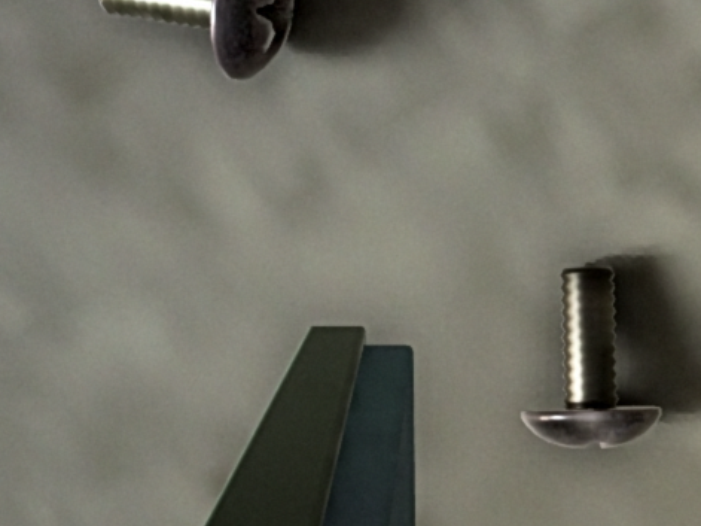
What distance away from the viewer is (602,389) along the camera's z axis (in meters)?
0.119

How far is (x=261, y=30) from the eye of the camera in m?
0.113

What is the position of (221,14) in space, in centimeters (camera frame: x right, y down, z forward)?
(-0.9, -1.7, 11.1)

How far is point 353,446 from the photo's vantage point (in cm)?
8.1

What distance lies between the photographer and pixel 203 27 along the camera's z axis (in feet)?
0.382

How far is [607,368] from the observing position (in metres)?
0.120

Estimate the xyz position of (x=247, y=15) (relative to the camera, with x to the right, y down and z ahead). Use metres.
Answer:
(-0.007, -0.017, 0.112)

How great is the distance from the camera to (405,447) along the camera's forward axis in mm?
87

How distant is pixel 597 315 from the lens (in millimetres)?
120

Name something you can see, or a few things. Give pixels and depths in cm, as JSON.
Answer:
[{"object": "screw", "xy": [591, 334], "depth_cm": 12.0}]

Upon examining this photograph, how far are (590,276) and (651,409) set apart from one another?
0.036ft

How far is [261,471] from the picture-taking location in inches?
3.00
